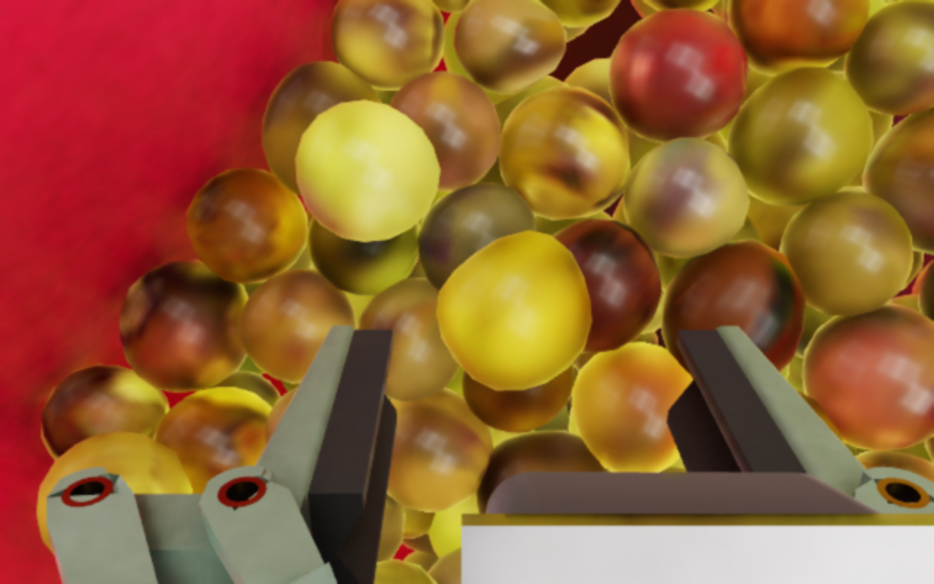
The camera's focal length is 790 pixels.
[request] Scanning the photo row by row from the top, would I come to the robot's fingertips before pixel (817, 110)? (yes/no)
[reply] No.
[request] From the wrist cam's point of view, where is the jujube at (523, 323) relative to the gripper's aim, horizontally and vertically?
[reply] Left: 0.001 m, then up: 0.003 m.
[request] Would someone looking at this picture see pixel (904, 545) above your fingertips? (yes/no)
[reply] No.
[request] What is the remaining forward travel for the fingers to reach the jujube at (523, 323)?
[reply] About 0.012 m.
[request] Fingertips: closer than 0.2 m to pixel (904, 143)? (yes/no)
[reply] Yes.
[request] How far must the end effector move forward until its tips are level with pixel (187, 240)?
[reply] About 0.074 m.
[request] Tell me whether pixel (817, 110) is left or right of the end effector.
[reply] Right.
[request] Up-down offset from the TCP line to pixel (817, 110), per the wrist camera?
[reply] Up: 0.041 m.
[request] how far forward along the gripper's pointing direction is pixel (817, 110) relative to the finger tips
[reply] About 0.053 m.
